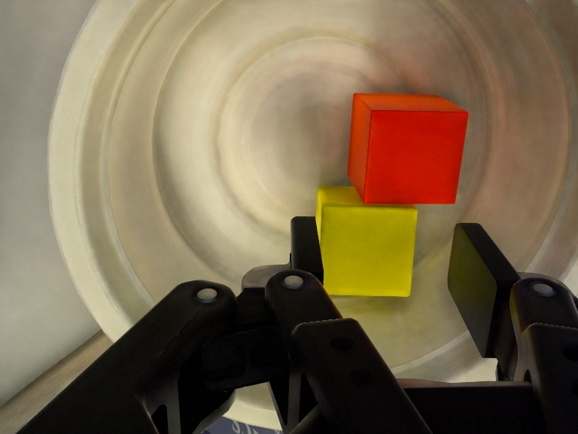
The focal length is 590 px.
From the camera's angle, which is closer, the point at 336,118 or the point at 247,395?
the point at 247,395

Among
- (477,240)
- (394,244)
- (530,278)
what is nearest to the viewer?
(530,278)

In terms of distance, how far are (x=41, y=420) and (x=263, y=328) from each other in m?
0.047

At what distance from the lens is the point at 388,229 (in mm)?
182

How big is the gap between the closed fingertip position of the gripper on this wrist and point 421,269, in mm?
44

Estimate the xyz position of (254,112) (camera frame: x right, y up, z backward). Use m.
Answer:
(-0.012, 0.035, -0.196)

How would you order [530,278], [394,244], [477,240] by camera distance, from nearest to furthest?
[530,278] < [477,240] < [394,244]

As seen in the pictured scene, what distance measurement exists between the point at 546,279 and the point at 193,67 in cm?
11.8

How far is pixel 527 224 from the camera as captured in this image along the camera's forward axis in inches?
7.29

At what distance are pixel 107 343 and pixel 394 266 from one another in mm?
106

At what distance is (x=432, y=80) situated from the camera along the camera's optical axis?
0.197m

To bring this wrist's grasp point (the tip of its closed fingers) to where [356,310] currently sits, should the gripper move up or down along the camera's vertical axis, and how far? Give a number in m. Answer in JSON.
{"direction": "down", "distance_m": 0.024}

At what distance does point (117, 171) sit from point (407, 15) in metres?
0.102

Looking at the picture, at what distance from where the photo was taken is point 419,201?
0.183m

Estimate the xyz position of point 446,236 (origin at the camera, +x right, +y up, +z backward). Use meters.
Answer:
(0.057, -0.007, -0.212)

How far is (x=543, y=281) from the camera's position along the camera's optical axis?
0.427ft

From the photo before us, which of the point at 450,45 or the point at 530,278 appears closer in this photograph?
the point at 530,278

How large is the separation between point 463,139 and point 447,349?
0.066 metres

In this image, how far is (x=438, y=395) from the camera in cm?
9.7

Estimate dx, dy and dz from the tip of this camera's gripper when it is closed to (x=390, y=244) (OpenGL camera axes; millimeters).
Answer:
(5, 0, -10)

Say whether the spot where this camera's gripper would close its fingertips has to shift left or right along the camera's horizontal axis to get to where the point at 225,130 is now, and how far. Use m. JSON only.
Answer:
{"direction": "left", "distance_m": 0.049}

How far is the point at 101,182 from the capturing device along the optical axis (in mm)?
151

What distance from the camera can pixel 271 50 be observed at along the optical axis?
18.9 centimetres

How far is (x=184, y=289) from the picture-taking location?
0.398 feet

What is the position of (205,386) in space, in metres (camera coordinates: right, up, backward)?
(-0.017, -0.035, -0.122)

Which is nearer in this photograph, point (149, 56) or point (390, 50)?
point (149, 56)

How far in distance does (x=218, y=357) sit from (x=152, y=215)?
2.91 inches
